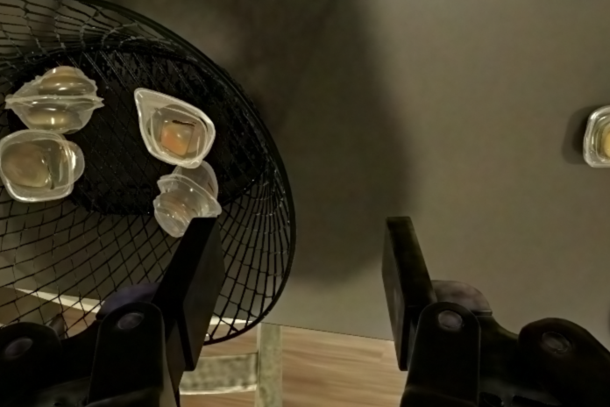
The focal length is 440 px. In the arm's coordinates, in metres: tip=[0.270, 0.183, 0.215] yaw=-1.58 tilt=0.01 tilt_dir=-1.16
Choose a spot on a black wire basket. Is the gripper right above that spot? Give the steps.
Black wire basket: pixel (266, 139)
Spot straight below the gripper: (312, 102)
Gap right in the picture ~ -0.015 m
Gap up in the picture ~ 0.018 m (measured parallel to the ground, though from here the point appears below the landing spot)
Picture right, in the arm's axes = (cos(yaw), sin(yaw)) = (cos(-1.58), sin(-1.58)) = (-0.009, -1.000)
Picture up, in the arm's axes = (-sin(yaw), cos(yaw)) = (1.000, -0.009)
Move = gap right * picture right + gap up * picture up = -0.015 * (-0.009, -1.000) + 0.018 * (1.000, -0.009) = (0.018, 0.015) m
New position = tip + move = (0.270, 0.183) + (0.018, 0.015) = (0.288, 0.198) m
Length of the move = sqrt(0.018**2 + 0.015**2) = 0.023 m
Lined up (within 0.02 m)? 0.023 >= 0.02, so no
